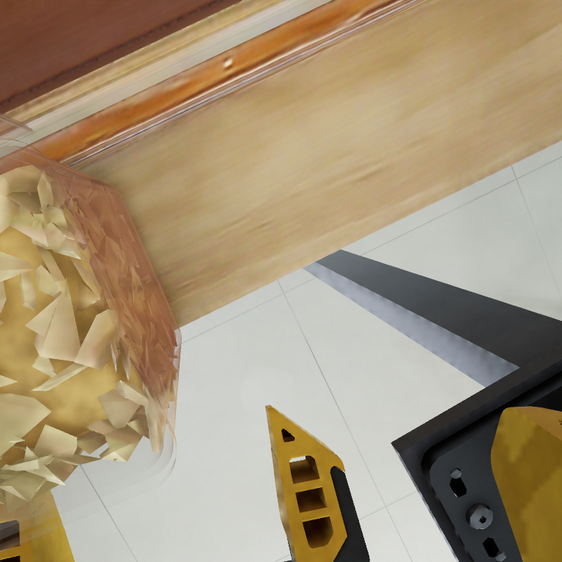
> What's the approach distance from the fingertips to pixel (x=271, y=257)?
156 mm.
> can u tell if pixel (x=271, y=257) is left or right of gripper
Right.
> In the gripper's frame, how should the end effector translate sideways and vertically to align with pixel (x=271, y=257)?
25 mm to the right / 45 mm down.
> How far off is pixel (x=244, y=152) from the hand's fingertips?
174 mm.
